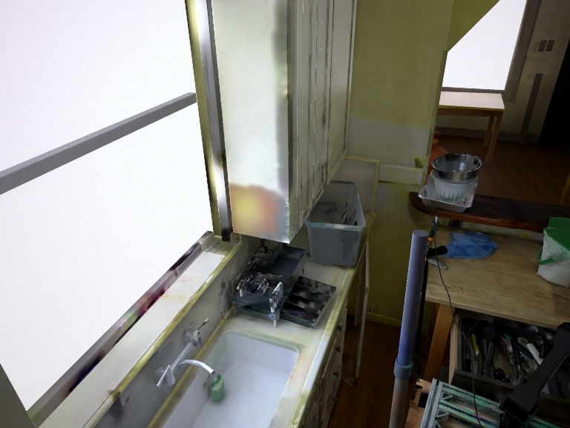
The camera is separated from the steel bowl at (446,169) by 2.22 metres.
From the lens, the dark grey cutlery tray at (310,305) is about 1.72 metres away.
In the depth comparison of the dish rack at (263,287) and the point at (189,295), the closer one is the point at (189,295).
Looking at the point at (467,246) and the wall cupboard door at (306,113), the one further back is the point at (467,246).
